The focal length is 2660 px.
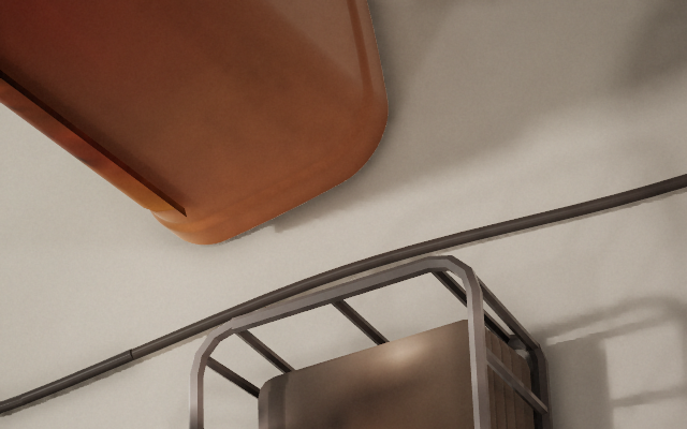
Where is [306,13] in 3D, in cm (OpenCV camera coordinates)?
(-1.4, -7.7, 101.1)

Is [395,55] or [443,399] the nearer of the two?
[443,399]

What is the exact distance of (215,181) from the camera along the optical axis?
3.372ft

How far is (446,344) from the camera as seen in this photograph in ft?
3.065

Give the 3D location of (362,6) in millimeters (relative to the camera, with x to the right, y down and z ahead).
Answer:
(8, -83, 1065)

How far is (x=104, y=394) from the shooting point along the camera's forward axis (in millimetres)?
1060

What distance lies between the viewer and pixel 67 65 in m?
0.955

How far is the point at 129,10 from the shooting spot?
3.073 ft

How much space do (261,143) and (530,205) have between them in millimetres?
107

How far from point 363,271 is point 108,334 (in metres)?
0.121

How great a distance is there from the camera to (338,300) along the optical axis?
0.938 meters

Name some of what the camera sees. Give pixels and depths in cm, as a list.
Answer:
- wire holder [544,404]: 94.1 cm

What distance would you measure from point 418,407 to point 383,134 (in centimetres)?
15.0

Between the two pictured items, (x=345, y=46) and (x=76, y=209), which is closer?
(x=345, y=46)

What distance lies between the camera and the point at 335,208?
1.038 metres

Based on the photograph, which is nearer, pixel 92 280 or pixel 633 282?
pixel 633 282

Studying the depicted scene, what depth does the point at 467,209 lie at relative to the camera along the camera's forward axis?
1.003 meters

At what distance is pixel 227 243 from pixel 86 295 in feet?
0.226
